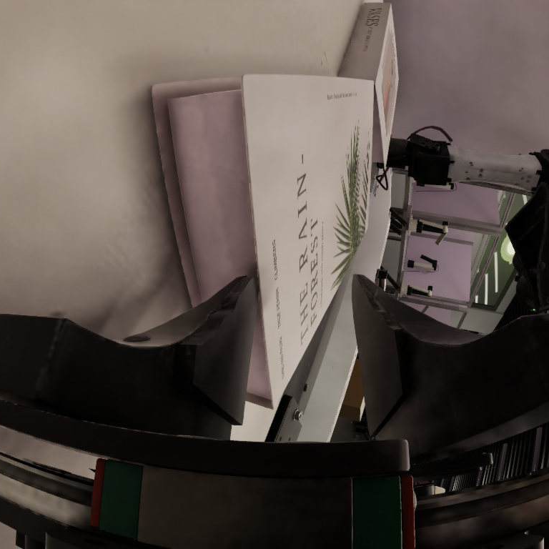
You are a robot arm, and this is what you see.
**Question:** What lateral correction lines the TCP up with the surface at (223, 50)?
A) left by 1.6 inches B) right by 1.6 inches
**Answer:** A) left by 1.6 inches

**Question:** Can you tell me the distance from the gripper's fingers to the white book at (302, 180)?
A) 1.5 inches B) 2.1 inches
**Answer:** B) 2.1 inches

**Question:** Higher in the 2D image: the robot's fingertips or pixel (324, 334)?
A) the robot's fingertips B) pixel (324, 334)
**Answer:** A) the robot's fingertips

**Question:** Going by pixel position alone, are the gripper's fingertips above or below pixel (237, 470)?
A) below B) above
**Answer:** B) above

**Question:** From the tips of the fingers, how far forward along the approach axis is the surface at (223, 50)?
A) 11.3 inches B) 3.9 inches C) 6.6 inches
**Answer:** B) 3.9 inches

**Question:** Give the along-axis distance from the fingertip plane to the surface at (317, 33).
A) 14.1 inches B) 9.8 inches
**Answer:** B) 9.8 inches

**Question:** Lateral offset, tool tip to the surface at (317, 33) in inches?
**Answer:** right by 0.7 inches

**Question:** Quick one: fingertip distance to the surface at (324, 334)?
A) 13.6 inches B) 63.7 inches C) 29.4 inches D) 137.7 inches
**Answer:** A) 13.6 inches

